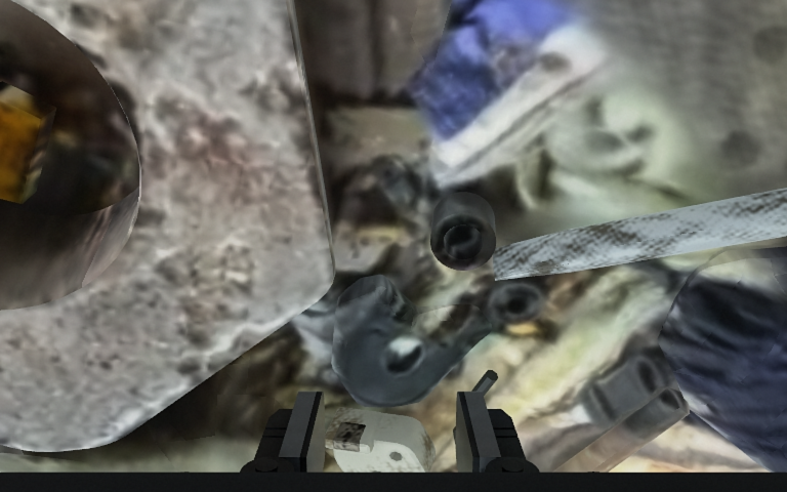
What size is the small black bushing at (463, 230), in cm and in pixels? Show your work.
True size ≈ 3.0 cm
Edge pixels: (463, 191), (463, 270)
Size in the image = 270 − 191 = 79 px
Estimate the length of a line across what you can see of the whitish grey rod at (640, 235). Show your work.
True size ≈ 1.6 cm
Edge pixels: (637, 216), (645, 260)
Size in the image = √((645 − 637)² + (260 − 216)²) = 45 px
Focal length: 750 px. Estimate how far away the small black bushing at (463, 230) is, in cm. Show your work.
Depth = focal length × true size / size in the image = 750 × 3.0 / 79 = 28.5 cm
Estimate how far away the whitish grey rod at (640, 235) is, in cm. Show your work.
Depth = focal length × true size / size in the image = 750 × 1.6 / 45 = 26.7 cm
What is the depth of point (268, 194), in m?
0.235
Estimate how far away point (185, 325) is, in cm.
25.7
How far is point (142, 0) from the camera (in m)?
0.203
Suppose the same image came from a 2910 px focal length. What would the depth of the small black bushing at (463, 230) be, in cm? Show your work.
Depth = focal length × true size / size in the image = 2910 × 3.0 / 79 = 110.5 cm
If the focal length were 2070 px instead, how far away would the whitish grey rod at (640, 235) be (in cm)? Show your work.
Depth = focal length × true size / size in the image = 2070 × 1.6 / 45 = 73.6 cm
